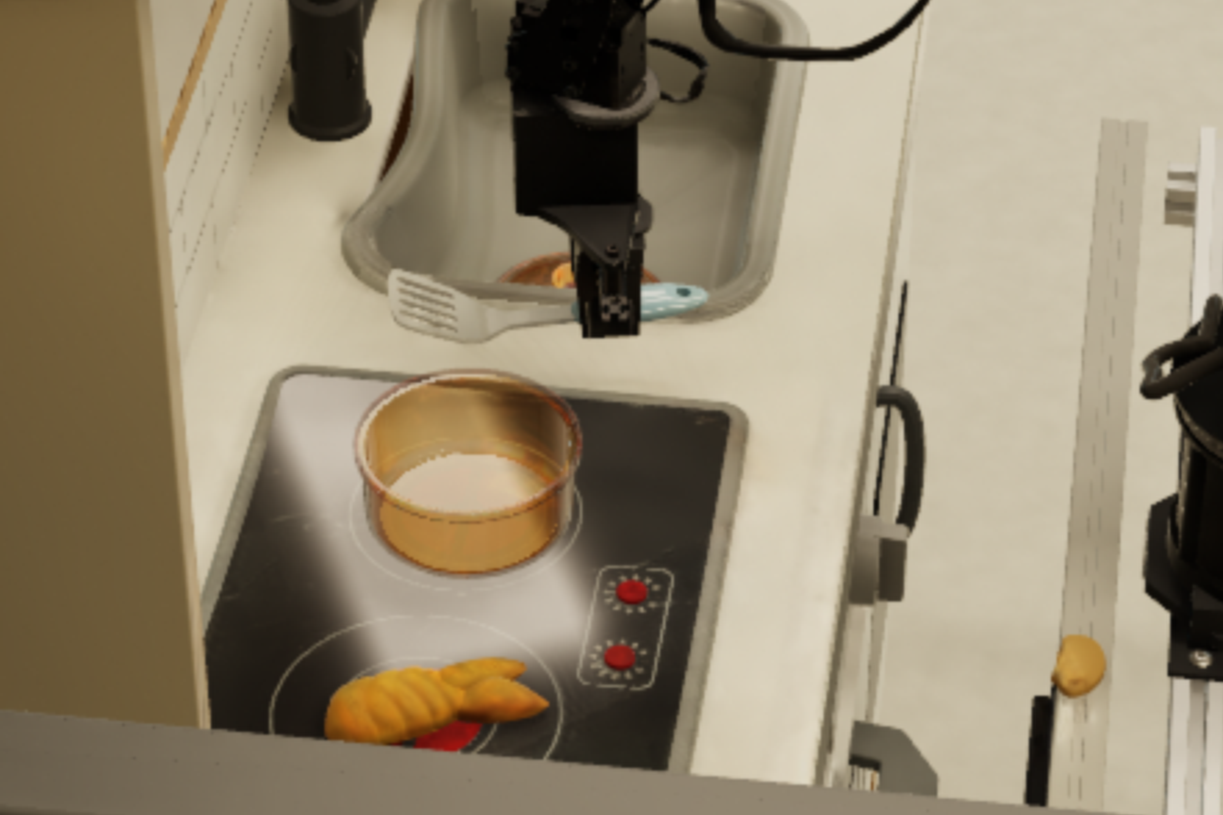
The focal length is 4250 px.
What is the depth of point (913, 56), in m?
1.92
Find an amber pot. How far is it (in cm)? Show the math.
Position in the image: (478, 467)
Opposite edges: (358, 474), (574, 474)
Size in pixels = 574 − 358 = 216 px
Real size ≈ 8.2 cm
Distance = focal length × real size / size in pixels = 4250 × 8.2 / 216 = 161.3 cm
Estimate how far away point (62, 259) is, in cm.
132.4
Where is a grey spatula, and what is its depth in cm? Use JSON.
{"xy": [467, 314], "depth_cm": 165.0}
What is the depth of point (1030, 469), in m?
2.52
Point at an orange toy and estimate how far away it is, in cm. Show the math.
Position in the image: (495, 694)
Opposite edges: (324, 719), (518, 682)
Size in pixels = √((518 − 324)² + (719 − 682)²) = 197 px
Real size ≈ 7.3 cm
Distance = focal length × real size / size in pixels = 4250 × 7.3 / 197 = 157.5 cm
